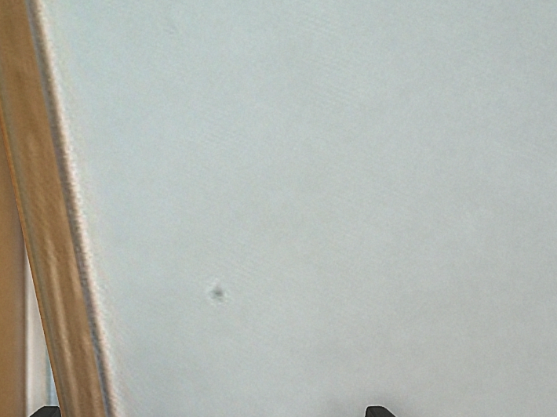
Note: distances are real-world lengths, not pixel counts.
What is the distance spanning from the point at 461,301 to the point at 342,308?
2.3cm

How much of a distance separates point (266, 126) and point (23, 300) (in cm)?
5.9

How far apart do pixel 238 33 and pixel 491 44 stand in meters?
0.045

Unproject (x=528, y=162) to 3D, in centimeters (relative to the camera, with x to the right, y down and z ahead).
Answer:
(4.6, -0.8, 11.6)

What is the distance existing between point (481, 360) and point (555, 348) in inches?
0.59

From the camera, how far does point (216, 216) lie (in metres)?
0.113

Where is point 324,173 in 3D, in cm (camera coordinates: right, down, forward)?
(0.8, -0.6, 11.3)

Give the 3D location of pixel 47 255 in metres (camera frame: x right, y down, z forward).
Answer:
(-0.044, 0.009, 0.112)

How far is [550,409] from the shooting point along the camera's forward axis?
0.127 m

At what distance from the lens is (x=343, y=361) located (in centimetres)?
12.1

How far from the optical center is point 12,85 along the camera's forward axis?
106mm

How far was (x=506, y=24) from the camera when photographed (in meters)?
0.111

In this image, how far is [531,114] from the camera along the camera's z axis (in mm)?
114

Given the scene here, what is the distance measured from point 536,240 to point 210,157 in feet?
0.210

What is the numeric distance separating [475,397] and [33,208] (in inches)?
3.74

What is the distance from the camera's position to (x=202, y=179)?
0.111 meters

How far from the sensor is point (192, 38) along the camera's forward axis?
0.107 metres

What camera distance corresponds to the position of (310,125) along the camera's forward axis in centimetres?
11.1
